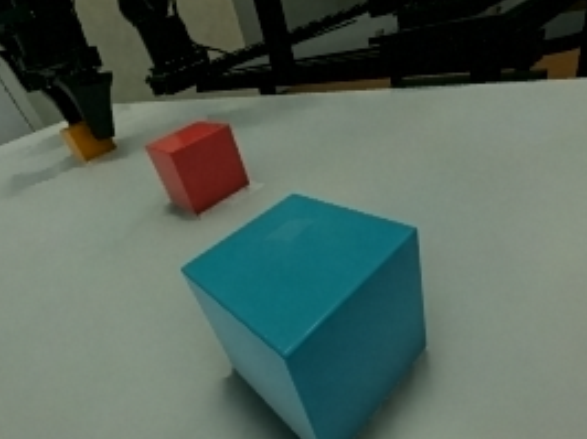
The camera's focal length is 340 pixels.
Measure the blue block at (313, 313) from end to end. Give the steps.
Actual size ≈ 5.5 cm
Edges: (245, 378), (408, 225)
Apparent size = √((408 - 245)² + (378 - 225)²) = 224 px
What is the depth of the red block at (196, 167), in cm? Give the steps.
Actual size ≈ 5.2 cm
Edges: (163, 184), (238, 147)
Apparent size = √((238 - 163)² + (184 - 147)²) = 84 px
Depth = focal length × actual size / apparent size = 340 × 5.2 / 84 = 21.0 cm
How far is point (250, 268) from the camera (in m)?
0.08
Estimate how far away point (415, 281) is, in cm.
7.8
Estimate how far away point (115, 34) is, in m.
1.54
